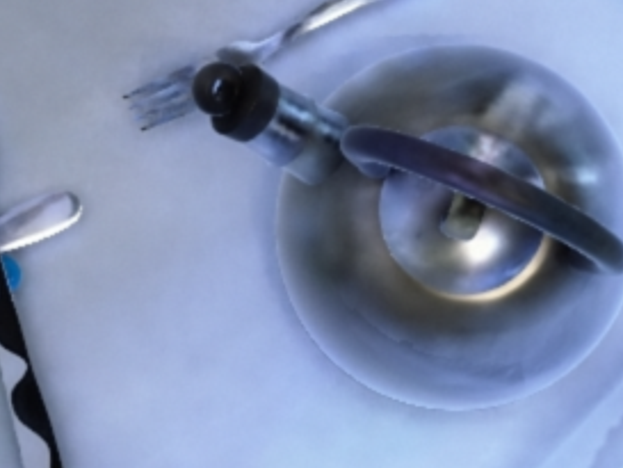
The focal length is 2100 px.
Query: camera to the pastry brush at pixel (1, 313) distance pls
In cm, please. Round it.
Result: around 112 cm
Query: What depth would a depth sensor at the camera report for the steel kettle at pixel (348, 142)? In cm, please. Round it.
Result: around 95 cm
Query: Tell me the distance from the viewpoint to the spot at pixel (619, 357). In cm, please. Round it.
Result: around 112 cm
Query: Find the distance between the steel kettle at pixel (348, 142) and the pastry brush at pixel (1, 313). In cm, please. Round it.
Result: around 26 cm
